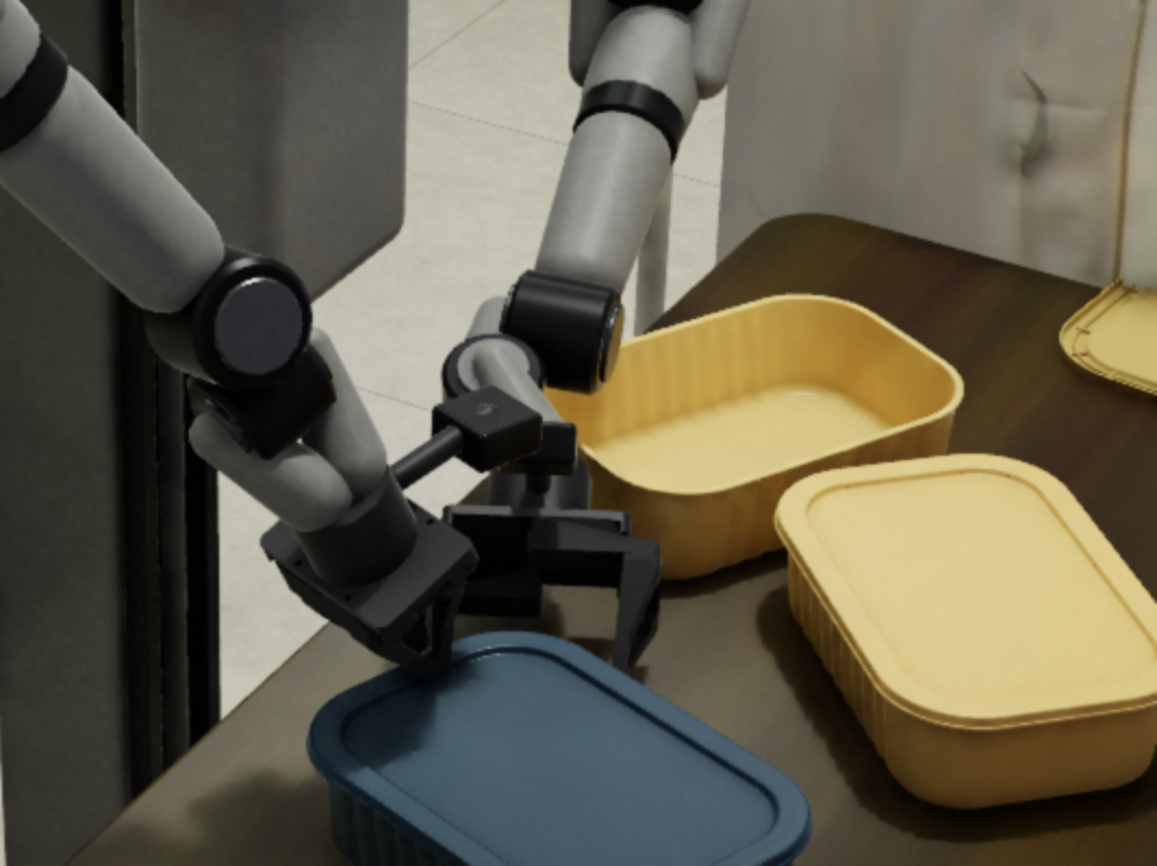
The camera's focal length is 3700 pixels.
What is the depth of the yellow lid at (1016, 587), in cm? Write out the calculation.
Physical size ~ 17.3 cm
Edge pixels: (825, 611), (1130, 573)
Size in pixels = sqrt((1130 - 825)**2 + (611 - 573)**2) = 307 px
Depth = focal length * physical size / size in pixels = 3700 * 17.3 / 307 = 208.5 cm
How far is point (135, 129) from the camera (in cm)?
208.5
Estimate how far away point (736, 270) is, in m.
2.43
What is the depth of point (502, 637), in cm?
193.5
